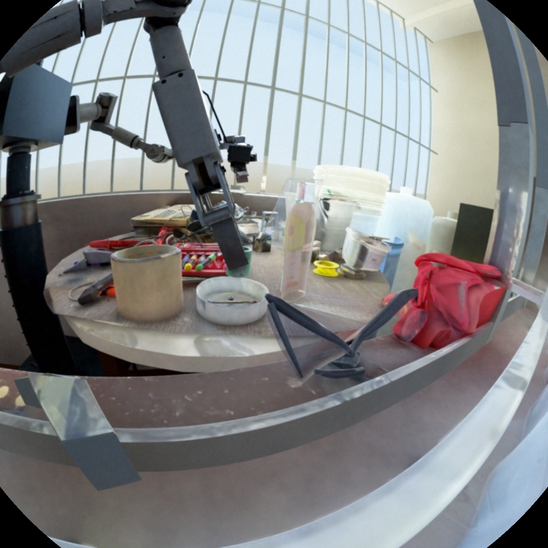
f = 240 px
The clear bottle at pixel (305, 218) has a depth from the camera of 12.0 inches.
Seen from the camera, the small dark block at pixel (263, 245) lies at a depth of 23.4 inches.
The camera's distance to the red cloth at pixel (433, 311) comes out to 8.2 inches.
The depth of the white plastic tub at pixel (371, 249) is 17.3 inches.
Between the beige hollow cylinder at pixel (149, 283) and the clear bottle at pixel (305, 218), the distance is 8.1 inches.
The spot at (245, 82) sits 34.6 inches from the camera.
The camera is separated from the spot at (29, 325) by 17.2 inches.
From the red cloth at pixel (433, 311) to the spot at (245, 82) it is 47.3 inches.
